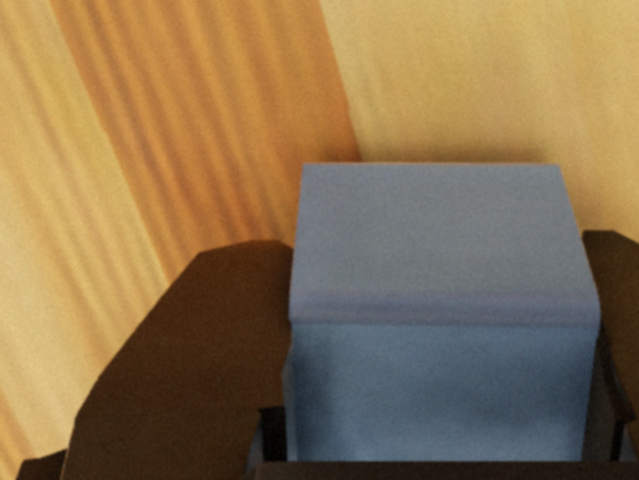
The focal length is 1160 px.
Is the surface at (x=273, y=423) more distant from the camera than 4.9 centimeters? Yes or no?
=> yes
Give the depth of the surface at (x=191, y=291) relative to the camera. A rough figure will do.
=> roughly 12 centimeters
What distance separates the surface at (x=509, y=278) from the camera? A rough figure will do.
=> roughly 11 centimeters
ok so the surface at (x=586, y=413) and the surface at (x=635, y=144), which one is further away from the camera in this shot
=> the surface at (x=635, y=144)
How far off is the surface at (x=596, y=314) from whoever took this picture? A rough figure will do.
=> roughly 11 centimeters
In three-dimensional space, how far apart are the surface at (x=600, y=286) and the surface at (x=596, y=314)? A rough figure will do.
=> roughly 1 centimeter
